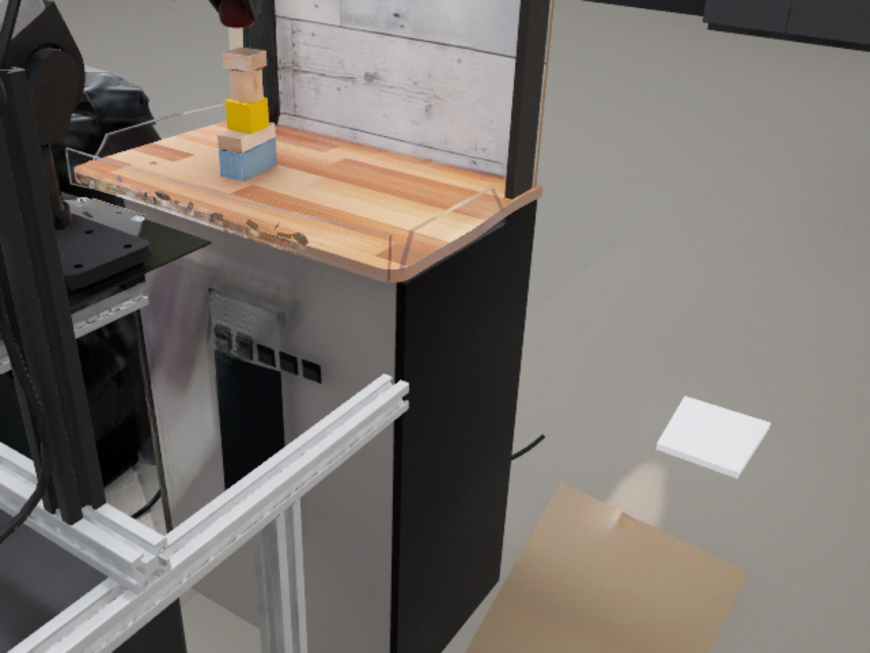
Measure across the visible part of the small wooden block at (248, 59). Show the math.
Physical size: about 4.0 cm
Endpoints: (222, 59), (266, 59)
Apparent size = 266 - 222 = 44 px
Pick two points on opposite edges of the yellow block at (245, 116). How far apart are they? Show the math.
Physical size: about 3.8 cm
Endpoints: (227, 116), (267, 116)
Apparent size = 267 - 227 = 40 px
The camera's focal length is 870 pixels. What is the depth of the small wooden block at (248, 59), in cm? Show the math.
Depth = focal length * physical size / apparent size = 870 * 4.0 / 44 = 79.1 cm
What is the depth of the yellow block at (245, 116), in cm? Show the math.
Depth = focal length * physical size / apparent size = 870 * 3.8 / 40 = 82.7 cm
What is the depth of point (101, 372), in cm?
117.5
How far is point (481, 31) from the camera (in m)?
0.83
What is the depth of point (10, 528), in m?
0.35
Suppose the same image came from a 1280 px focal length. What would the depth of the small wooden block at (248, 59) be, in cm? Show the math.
Depth = focal length * physical size / apparent size = 1280 * 4.0 / 44 = 116.4 cm
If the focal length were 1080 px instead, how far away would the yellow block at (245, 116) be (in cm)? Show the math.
Depth = focal length * physical size / apparent size = 1080 * 3.8 / 40 = 102.6 cm
